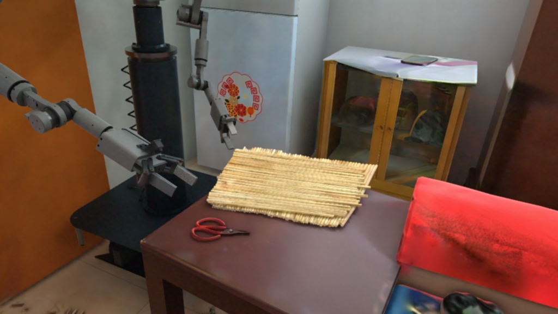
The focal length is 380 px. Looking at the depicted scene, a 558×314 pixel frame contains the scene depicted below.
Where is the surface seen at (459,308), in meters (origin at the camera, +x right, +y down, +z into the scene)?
(0.397, 0.333, 0.829)

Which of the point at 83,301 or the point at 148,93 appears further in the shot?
the point at 83,301

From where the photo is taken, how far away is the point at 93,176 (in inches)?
58.89

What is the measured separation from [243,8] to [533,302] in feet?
5.015

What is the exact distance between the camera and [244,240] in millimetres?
1004

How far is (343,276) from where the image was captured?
35.43 inches

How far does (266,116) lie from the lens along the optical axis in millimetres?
1908

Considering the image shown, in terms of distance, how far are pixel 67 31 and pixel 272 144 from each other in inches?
40.74

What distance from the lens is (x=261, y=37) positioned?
174.9 centimetres

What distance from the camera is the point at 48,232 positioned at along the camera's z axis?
1386mm

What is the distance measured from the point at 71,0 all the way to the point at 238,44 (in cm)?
74.9

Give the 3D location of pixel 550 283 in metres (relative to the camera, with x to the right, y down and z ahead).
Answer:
(0.595, 0.278, 0.824)

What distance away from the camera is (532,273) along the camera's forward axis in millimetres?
837

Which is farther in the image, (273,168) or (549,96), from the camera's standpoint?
(549,96)

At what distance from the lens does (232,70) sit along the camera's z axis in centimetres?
187.8

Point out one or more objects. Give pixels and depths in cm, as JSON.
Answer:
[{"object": "yellow straw mat", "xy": [292, 184], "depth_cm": 123.9}, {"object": "red cloth", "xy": [446, 224], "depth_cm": 91.2}, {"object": "red handled scissors", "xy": [244, 232], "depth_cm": 102.2}, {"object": "phone", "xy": [416, 61], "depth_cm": 180.3}]

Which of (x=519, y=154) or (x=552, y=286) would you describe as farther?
(x=519, y=154)

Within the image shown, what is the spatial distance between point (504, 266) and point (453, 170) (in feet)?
4.865
